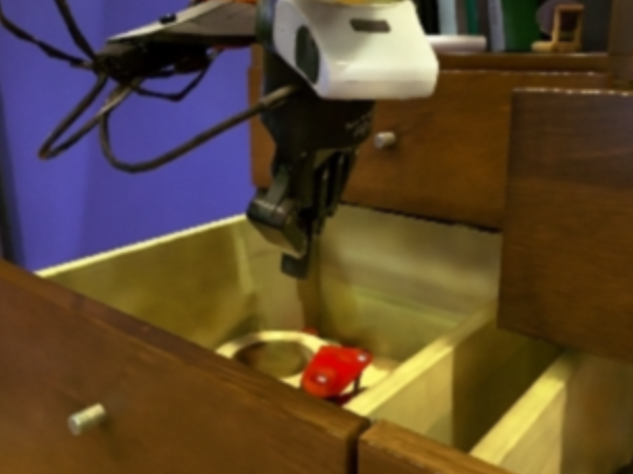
<question>depth check: the surface at 199,294 vs the books seen at 511,19, which is farther</question>
<answer>books seen at 511,19</answer>
<question>From where this photo was taken, how far away is the surface at 445,392? Use cm. A rough figure will do.</question>
<answer>35</answer>
<question>From where the camera sits, does the surface at 114,286 lie nearer than the surface at 447,32? Write 1 for yes and 0 for no.</question>
<answer>1</answer>
<question>Could you tell me how far apart the books seen at 511,19 and the surface at 445,392 really are? Use cm. A rough figure will do.</question>
<answer>53</answer>
<question>how far apart the surface at 114,286 and the surface at 447,32
Use cm. A rough figure will do.</question>
<answer>45</answer>
<question>Is the surface at 392,102 farther from the camera than the surface at 267,69, or is it the other way around?</question>
<answer>surface at 392,102</answer>
<question>Tell me the distance between the surface at 267,69 and the surface at 199,294. Use cm. A rough figure will do.</question>
<answer>27</answer>
<question>How far off is the surface at 392,102 from the surface at 139,17? Use cm. A rough figure will do.</question>
<answer>101</answer>
